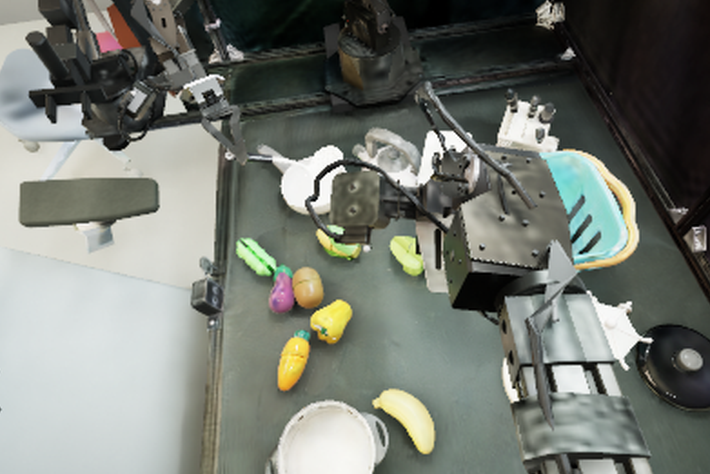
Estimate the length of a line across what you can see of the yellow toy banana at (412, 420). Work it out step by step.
Physical span ≈ 8.4 cm
Endpoints: (385, 392), (433, 441)
Span in the image = √((433 − 385)² + (441 − 392)²) = 69 px
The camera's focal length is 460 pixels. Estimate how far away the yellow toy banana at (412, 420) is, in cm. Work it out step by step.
Distance = focal length × physical span / span in the image = 460 × 8.4 / 69 = 56.0 cm
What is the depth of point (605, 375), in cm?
20.2
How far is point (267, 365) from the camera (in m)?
0.67
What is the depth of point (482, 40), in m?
1.04
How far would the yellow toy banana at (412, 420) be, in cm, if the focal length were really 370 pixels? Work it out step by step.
Distance = focal length × physical span / span in the image = 370 × 8.4 / 69 = 45.0 cm
